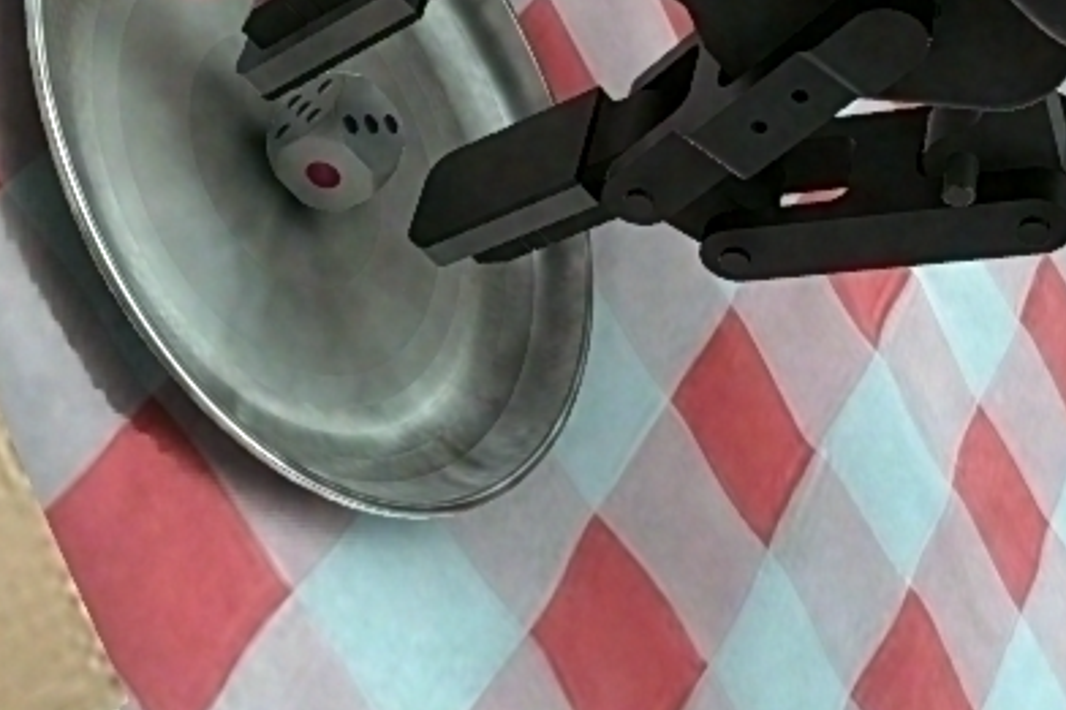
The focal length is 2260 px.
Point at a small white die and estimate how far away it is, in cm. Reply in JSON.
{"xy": [346, 112], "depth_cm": 38.4}
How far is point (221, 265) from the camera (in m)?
0.378
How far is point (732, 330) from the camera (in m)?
0.496
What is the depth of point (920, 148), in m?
0.358
